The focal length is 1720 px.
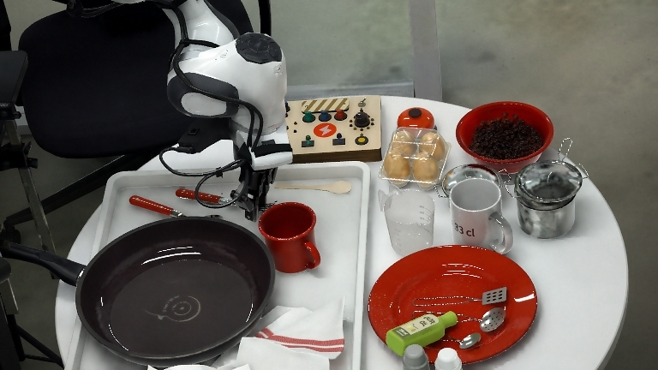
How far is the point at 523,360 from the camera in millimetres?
2553

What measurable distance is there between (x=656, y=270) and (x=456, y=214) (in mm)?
1140

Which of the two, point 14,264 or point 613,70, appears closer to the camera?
point 14,264

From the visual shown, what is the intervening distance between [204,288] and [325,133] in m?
0.40

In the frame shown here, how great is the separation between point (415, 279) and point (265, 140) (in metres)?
0.33

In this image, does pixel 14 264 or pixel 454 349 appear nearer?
pixel 454 349

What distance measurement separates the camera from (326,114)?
2.98 meters

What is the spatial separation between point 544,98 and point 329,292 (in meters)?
1.64

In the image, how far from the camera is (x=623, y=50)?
4.31m

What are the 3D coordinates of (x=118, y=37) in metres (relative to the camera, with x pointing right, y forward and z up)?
(-0.457, 3.740, 0.321)

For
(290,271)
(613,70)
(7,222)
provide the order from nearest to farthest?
1. (290,271)
2. (7,222)
3. (613,70)

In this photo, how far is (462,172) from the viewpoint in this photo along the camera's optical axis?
9.227 feet

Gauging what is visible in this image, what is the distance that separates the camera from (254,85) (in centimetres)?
255.6

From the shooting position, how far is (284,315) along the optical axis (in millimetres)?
2640

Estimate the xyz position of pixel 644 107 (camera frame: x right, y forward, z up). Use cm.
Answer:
(75.7, 413.0, 18.6)

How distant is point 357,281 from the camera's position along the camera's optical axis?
2671 mm

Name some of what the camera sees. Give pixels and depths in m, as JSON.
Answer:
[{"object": "white mug", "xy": [480, 208], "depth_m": 2.768}, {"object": "clear food pack", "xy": [401, 167], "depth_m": 2.833}, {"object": "red bowl", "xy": [537, 117], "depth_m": 2.907}, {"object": "steel pot", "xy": [565, 217], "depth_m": 2.723}, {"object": "clear measuring cup", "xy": [410, 212], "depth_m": 2.765}, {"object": "black frying pan", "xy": [131, 301], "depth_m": 2.718}]

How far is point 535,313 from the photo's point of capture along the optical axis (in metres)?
2.59
